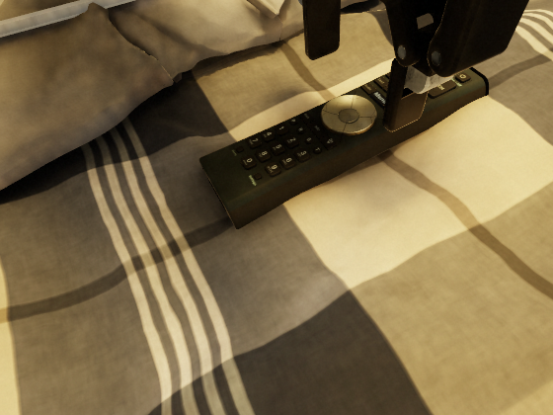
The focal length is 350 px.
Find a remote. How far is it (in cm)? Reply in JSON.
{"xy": [342, 139], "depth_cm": 20.7}
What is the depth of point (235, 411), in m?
0.142
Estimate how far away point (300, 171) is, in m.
0.201
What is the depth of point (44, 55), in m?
0.205
